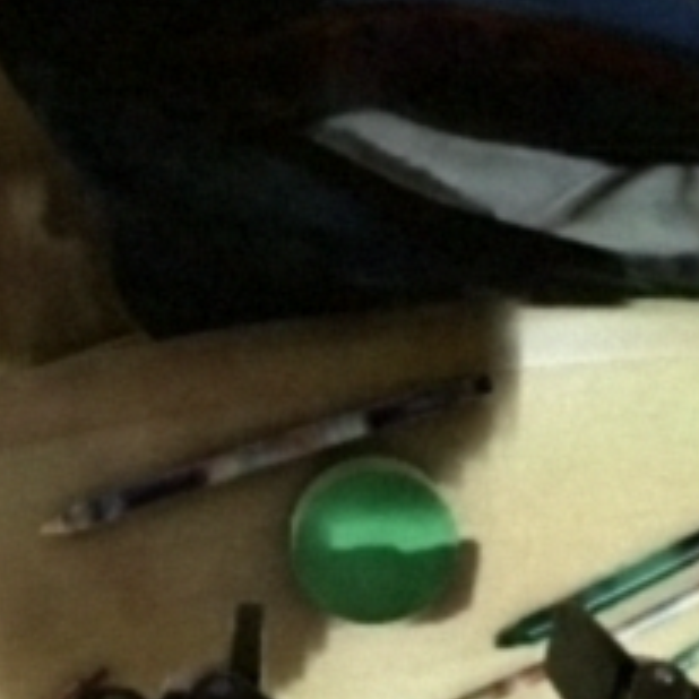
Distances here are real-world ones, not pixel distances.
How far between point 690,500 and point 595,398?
0.066 m

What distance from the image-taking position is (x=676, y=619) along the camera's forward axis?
0.254m

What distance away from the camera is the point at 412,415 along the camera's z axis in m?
0.226

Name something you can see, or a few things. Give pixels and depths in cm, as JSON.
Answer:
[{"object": "green lid", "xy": [388, 554], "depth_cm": 22.0}, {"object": "backpack", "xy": [605, 45], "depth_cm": 16.8}]

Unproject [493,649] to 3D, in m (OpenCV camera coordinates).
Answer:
(0.063, 0.122, 0.248)

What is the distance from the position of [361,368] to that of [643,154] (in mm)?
148

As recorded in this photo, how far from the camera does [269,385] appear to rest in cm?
23.0

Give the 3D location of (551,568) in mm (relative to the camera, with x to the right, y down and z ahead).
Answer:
(83, 85, 246)

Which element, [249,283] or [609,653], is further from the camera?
[249,283]

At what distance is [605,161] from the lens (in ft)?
0.823

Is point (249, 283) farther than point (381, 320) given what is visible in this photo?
Yes

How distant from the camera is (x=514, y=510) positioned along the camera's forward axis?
0.242 meters

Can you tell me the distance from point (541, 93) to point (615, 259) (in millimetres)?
74

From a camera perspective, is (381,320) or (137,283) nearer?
(381,320)

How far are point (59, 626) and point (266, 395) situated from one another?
0.130 metres

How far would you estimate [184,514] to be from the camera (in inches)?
9.11

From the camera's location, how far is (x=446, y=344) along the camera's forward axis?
235 mm

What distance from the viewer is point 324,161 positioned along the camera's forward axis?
15.9 centimetres
